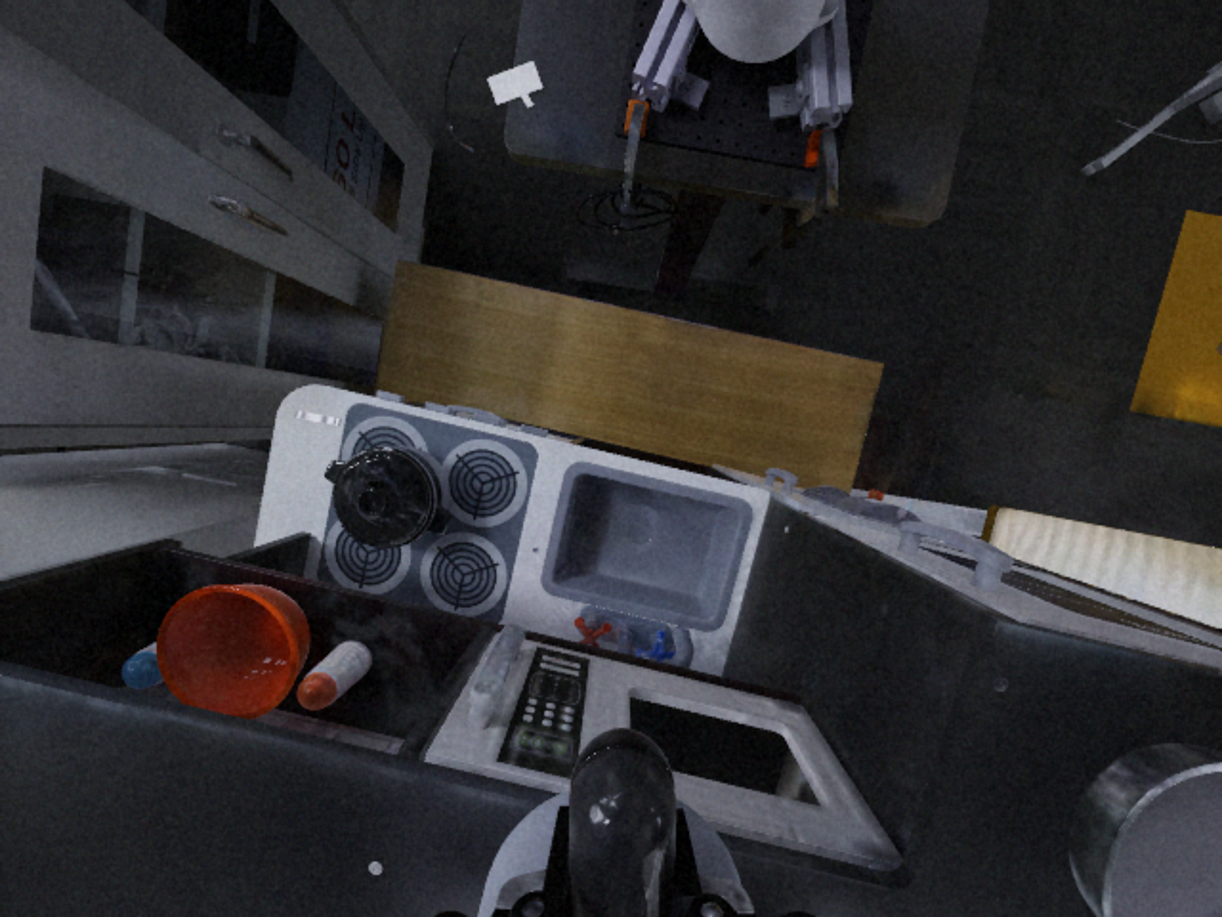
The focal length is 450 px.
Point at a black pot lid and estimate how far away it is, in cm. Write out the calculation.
Pixel: (403, 491)
Endpoints: (332, 497), (434, 497)
Apparent span = 434 - 332 = 102 px
Real span ≈ 11.7 cm
Distance = focal length · real span / apparent span = 450 · 11.7 / 102 = 51.6 cm
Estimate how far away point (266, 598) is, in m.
0.346
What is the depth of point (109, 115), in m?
0.580
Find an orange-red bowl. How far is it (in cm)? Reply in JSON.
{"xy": [241, 629], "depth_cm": 39.3}
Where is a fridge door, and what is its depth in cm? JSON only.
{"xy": [986, 564], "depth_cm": 28.9}
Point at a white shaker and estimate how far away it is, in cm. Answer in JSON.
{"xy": [337, 673], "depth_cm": 36.1}
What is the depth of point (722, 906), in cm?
10.7
